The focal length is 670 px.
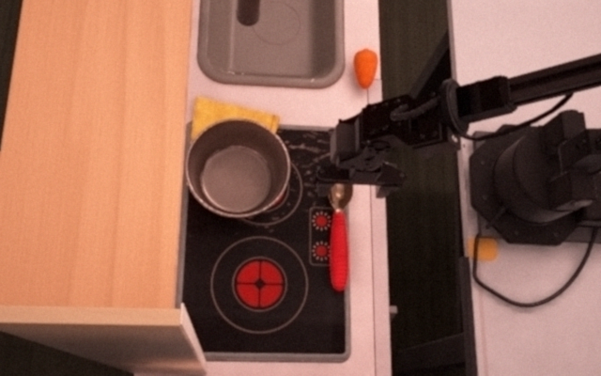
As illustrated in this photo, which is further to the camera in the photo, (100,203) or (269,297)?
(269,297)

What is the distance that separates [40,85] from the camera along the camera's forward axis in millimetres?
314

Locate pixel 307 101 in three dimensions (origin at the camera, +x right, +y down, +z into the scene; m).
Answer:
(0.009, -0.109, 0.853)

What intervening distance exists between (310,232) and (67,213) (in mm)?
514

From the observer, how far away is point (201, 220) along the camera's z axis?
30.96 inches

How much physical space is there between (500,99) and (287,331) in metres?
0.363

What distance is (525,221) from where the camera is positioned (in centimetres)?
80.4

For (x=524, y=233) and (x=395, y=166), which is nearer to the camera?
(x=395, y=166)

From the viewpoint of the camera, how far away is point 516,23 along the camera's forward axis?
926 millimetres

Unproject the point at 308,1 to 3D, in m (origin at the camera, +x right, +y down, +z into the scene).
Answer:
(0.011, -0.265, 0.956)

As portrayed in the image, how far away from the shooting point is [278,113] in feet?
2.770

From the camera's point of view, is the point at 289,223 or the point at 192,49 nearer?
the point at 289,223

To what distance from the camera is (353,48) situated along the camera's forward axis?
884 millimetres

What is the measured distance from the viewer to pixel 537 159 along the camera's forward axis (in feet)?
2.502

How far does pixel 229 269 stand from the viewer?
0.773 m

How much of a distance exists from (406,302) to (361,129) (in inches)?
29.75

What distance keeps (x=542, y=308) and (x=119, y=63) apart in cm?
64.7
